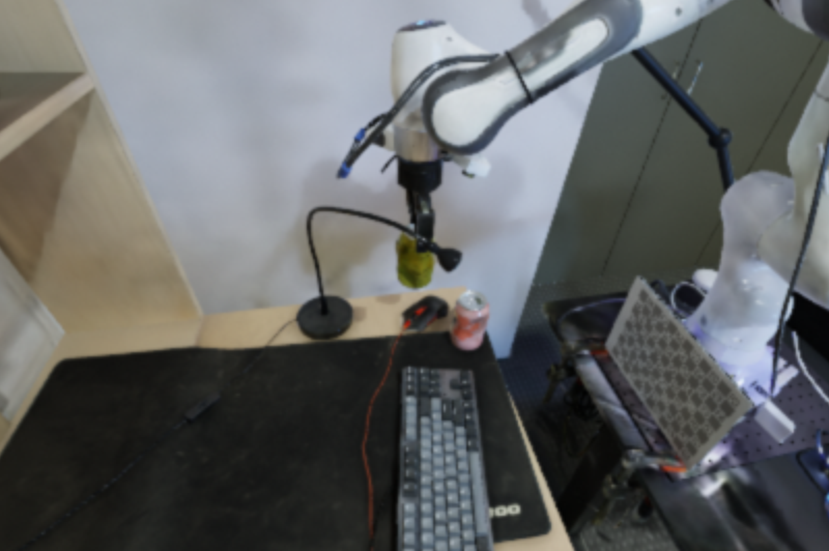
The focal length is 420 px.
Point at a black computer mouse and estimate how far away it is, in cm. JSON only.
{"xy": [411, 320], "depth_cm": 88.2}
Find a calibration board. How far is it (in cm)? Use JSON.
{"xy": [651, 363], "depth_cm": 75.8}
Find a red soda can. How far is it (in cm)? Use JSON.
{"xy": [473, 322], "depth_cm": 79.3}
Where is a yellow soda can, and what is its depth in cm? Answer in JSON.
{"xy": [409, 259], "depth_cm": 77.1}
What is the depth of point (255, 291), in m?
1.28
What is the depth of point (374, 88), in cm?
99.0
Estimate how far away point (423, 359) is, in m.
0.83
